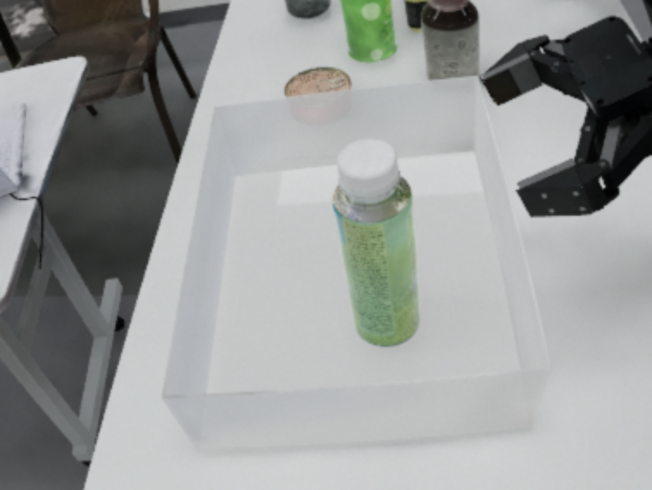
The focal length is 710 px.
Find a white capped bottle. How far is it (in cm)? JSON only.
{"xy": [380, 280], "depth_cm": 50.0}
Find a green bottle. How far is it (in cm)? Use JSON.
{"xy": [366, 6], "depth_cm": 79.4}
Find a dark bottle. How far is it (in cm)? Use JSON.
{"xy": [457, 49], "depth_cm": 73.6}
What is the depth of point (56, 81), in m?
1.23
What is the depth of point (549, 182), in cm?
38.0
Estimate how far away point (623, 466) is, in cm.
44.6
